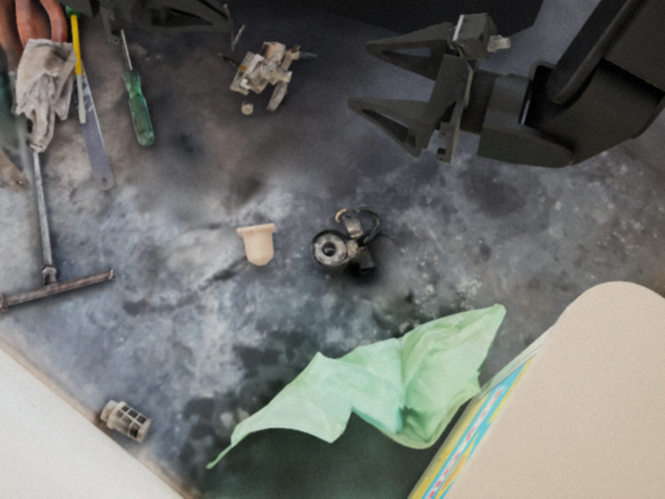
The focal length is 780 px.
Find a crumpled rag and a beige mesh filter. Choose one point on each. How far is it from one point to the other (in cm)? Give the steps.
Crumpled rag: pixel (31, 76), depth ≈ 94.6 cm
Beige mesh filter: pixel (116, 418), depth ≈ 80.5 cm
Offset in the image plane ≈ 40.9 cm
Depth offset = 94.6 - 80.5 = 14.1 cm
Total distance = sqrt(offset in the image plane^2 + depth offset^2) = sqrt(40.9^2 + 14.1^2) = 43.3 cm
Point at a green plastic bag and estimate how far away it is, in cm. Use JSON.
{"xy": [407, 377], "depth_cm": 79.4}
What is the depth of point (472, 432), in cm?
62.5
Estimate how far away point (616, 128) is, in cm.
60.4
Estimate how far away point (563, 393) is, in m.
0.48
